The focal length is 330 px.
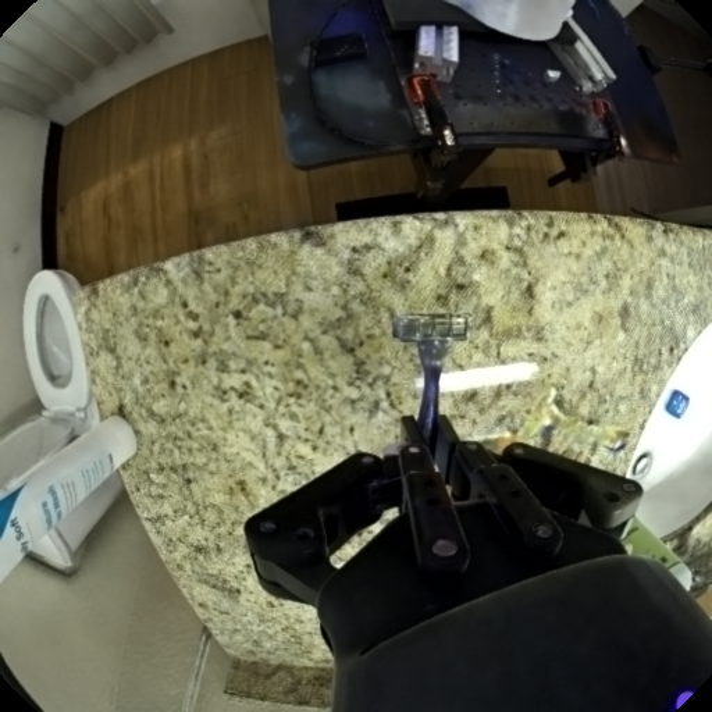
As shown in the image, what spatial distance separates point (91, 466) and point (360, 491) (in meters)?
0.222

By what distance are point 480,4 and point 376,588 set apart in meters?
0.447

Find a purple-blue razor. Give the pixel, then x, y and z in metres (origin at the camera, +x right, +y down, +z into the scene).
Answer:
(442, 328), at (0.041, -0.013, 0.152)

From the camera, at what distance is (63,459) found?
0.536 ft

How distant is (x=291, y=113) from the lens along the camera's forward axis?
29.3cm

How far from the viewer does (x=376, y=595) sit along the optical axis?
0.058 meters

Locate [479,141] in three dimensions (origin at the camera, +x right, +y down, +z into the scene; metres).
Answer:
(0.137, -0.239, 0.294)

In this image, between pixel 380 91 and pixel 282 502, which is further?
pixel 380 91

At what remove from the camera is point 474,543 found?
7.2 cm

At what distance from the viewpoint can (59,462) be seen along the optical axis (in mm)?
159

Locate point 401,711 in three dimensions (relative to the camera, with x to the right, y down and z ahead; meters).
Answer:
(0.006, 0.043, 0.023)

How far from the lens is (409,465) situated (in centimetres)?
11.0

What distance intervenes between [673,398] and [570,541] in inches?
22.09

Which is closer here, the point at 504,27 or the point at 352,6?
the point at 504,27

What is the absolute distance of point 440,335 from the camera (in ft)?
0.490

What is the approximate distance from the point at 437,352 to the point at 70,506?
0.903 ft

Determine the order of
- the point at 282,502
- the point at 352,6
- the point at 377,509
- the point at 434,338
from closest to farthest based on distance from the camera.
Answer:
the point at 282,502, the point at 377,509, the point at 434,338, the point at 352,6

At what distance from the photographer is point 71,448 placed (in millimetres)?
177
